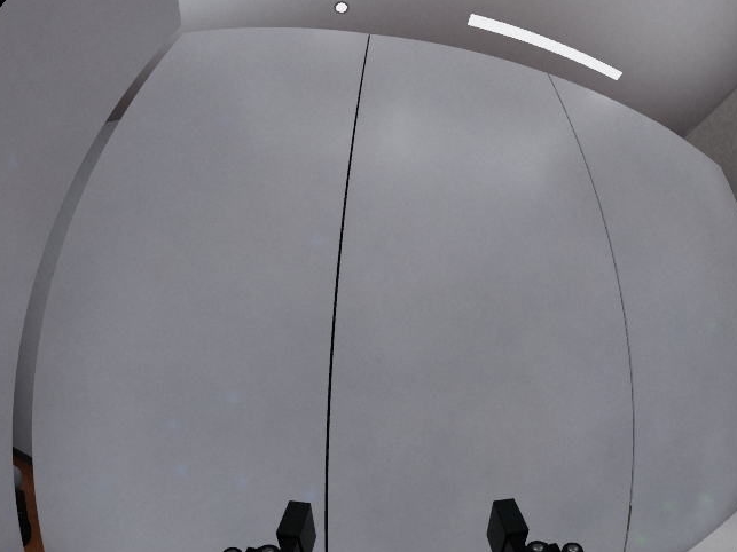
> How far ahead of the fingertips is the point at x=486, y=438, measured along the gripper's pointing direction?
8.8 inches
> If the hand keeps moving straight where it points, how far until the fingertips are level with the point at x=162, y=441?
6.4 inches
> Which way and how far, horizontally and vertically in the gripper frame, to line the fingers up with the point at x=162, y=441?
left: 9.5 inches, then down: 3.6 inches
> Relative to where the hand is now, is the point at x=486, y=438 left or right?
right
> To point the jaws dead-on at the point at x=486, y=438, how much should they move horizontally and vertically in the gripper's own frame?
right: 3.8 inches, then down: 3.9 inches
